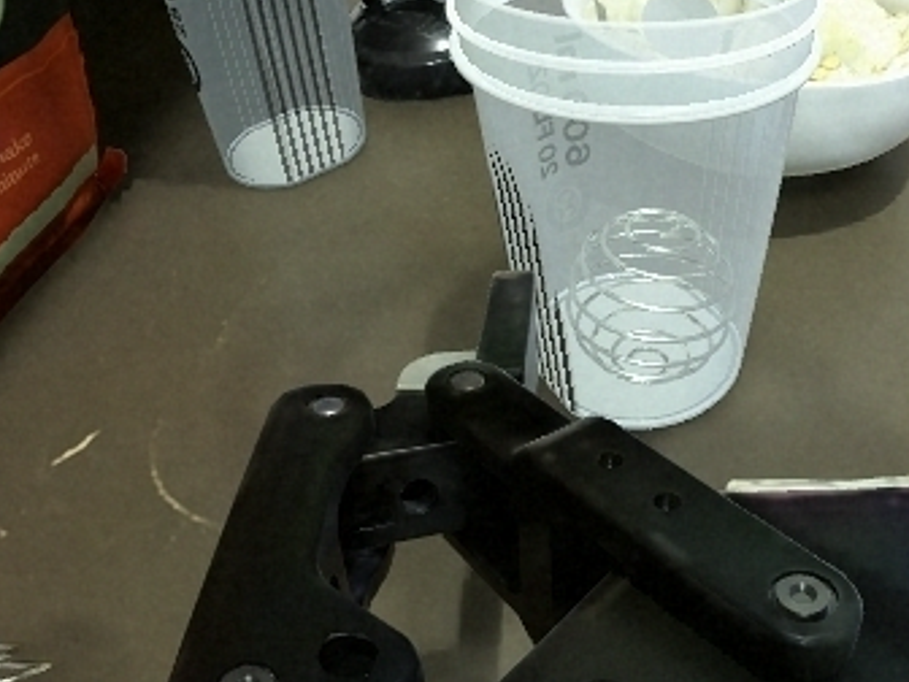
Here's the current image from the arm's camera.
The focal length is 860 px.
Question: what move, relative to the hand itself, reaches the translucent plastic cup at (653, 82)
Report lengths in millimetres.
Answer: 19 to the left, 39 up and 16 forward

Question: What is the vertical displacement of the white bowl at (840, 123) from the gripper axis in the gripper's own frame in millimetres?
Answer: 5 up

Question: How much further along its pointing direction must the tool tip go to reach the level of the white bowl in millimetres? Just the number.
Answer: 128

